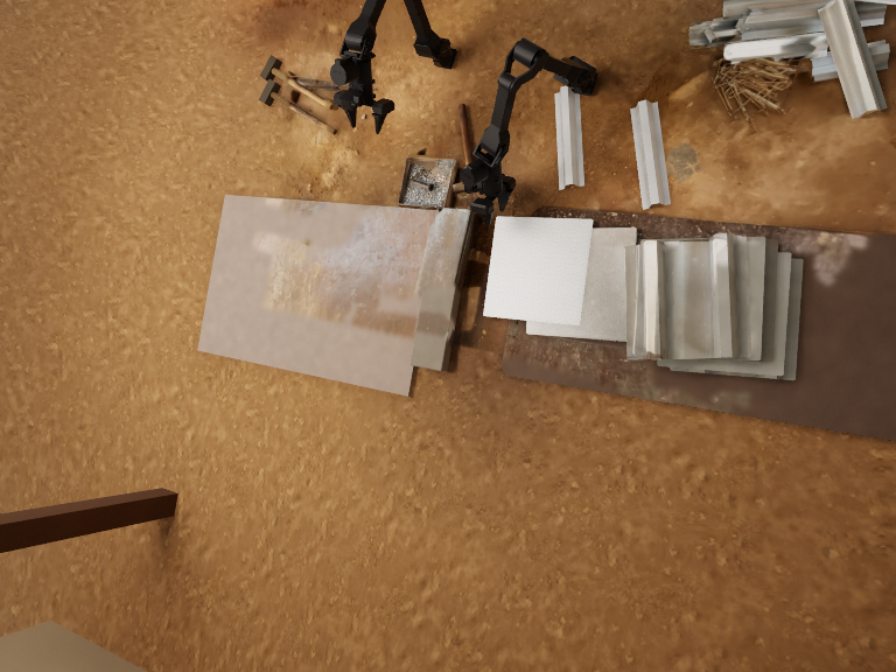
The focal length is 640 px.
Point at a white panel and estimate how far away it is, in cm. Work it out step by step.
Location: (548, 256)
Endpoints: (531, 320), (544, 218)
Size in the image = sqrt((544 - 531)**2 + (320 - 218)**2) = 103 px
Real size ~ 31.3 cm
Distance from the camera = focal length * real size / size in the image = 640 * 31.3 / 103 = 194.5 cm
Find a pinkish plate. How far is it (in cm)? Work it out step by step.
Location: (349, 312)
Endpoints: (304, 373), (332, 203)
Size in the image = sqrt((332 - 304)**2 + (373 - 203)**2) = 172 px
Real size ~ 61.5 cm
Distance from the camera = focal length * real size / size in the image = 640 * 61.5 / 172 = 228.8 cm
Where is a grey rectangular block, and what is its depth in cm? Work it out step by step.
Location: (433, 343)
Endpoints: (428, 368), (456, 208)
Size in the image = sqrt((456 - 428)**2 + (368 - 208)**2) = 162 px
Real size ~ 51.6 cm
Distance from the camera = focal length * real size / size in the image = 640 * 51.6 / 162 = 203.9 cm
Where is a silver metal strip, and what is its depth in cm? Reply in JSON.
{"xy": [789, 46], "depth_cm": 168.1}
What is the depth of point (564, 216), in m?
1.923
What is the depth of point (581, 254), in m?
1.873
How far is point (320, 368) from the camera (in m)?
2.238
